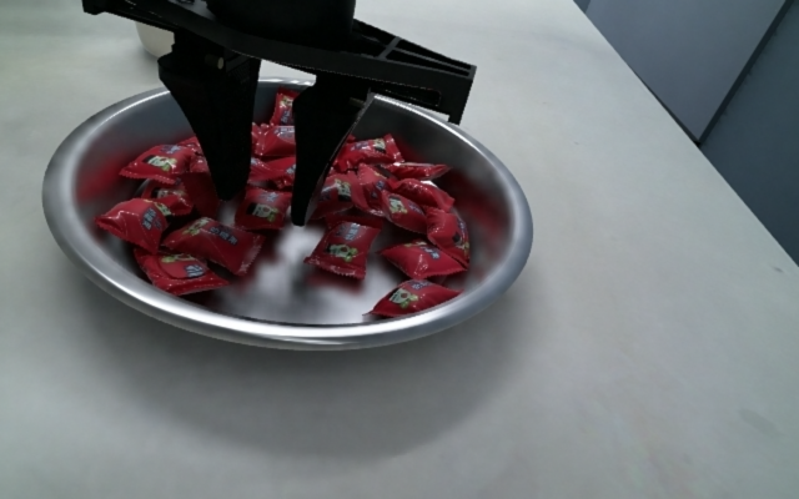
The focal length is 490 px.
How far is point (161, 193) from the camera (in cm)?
25.1
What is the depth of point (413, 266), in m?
0.242
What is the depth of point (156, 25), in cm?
21.0
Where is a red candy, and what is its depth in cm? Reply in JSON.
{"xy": [271, 213], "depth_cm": 25.5}
